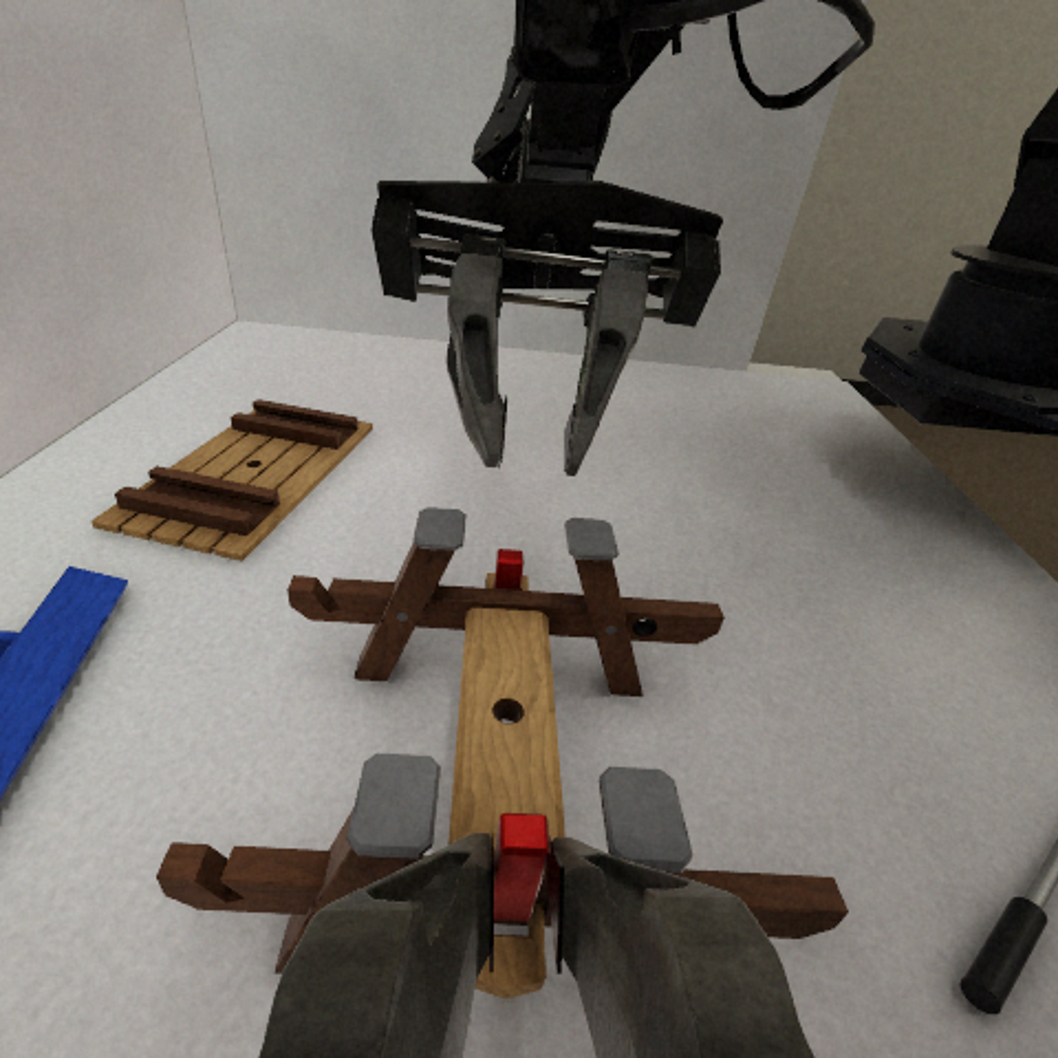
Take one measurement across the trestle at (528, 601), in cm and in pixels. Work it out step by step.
Real size ≈ 19.1 cm
Opposite edges: (288, 587), (722, 613)
Size in the image = sqrt((722 - 288)^2 + (613 - 587)^2) = 435 px
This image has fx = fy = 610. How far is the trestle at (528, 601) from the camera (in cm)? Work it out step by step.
Distance = focal length * real size / size in the image = 610 * 19.1 / 435 = 26.8 cm
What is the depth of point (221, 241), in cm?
66.2
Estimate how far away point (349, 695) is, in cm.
28.5
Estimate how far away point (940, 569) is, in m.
0.41
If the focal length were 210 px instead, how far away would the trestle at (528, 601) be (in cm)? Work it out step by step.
Distance = focal length * real size / size in the image = 210 * 19.1 / 435 = 9.2 cm
